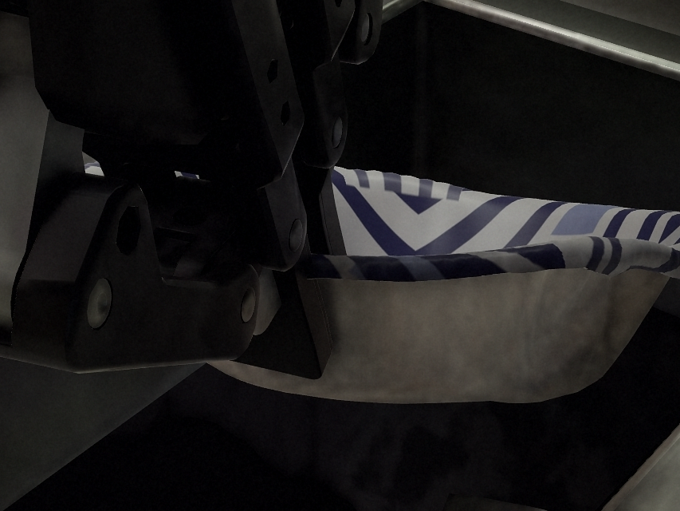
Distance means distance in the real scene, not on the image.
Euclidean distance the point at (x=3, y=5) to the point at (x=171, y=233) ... 2.4 inches.
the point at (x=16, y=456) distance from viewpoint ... 15.0 inches.
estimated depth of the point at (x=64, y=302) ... 6.9 inches.
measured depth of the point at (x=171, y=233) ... 9.1 inches.
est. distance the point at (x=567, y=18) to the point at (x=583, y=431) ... 8.2 inches.
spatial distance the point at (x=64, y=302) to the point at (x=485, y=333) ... 4.7 inches.
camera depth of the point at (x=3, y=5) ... 7.0 inches.
